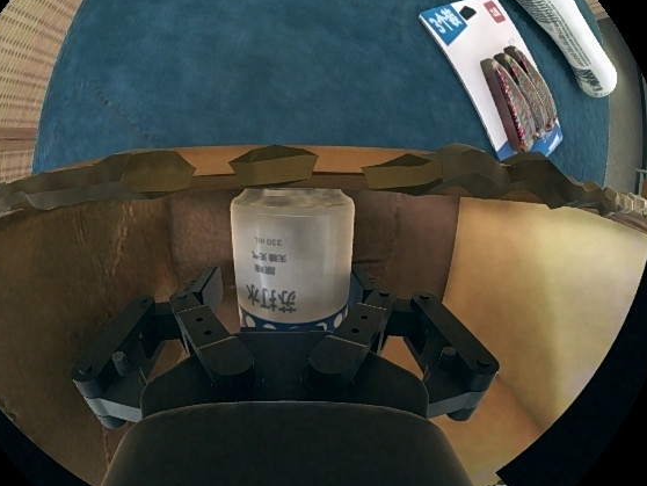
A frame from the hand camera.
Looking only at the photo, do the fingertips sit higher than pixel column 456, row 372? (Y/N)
Y
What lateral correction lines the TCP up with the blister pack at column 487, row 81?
7 inches to the right
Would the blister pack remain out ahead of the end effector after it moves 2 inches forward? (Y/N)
N
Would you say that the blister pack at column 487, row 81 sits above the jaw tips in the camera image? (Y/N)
Y
